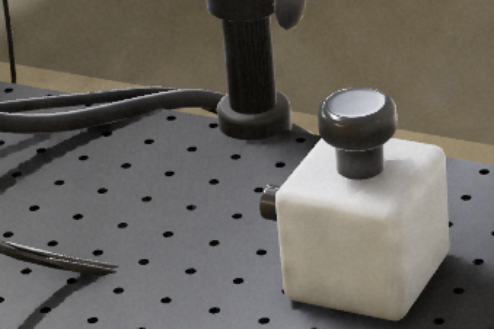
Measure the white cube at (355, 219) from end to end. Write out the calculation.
True size ≈ 10.5 cm
Endpoints: (301, 302), (408, 141)
Size in the image = √((408 - 301)² + (302 - 141)²) = 193 px
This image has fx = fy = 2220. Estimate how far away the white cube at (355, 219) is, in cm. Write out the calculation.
Distance = focal length × true size / size in the image = 2220 × 10.5 / 193 = 120.8 cm
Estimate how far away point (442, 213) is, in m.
1.21
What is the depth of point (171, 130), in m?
1.38
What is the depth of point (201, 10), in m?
3.26
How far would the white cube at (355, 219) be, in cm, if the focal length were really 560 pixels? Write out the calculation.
Distance = focal length × true size / size in the image = 560 × 10.5 / 193 = 30.5 cm
